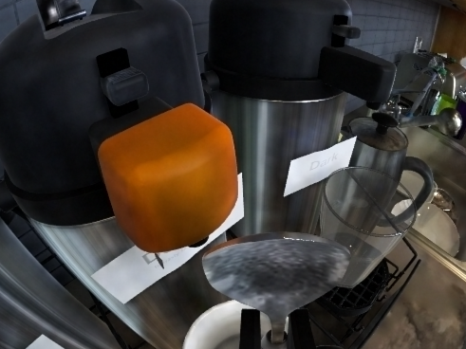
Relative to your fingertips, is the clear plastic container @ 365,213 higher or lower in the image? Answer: Higher
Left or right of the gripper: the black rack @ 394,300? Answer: Right
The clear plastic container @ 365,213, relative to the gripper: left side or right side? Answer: Right
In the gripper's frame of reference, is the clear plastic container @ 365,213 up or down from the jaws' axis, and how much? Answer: Down by 0.030 m
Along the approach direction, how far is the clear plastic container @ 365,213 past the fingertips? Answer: 0.205 m
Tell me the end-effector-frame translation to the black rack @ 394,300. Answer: Right by 0.154 m, down by 0.125 m and forward by 0.160 m
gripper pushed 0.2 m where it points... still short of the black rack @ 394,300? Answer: No
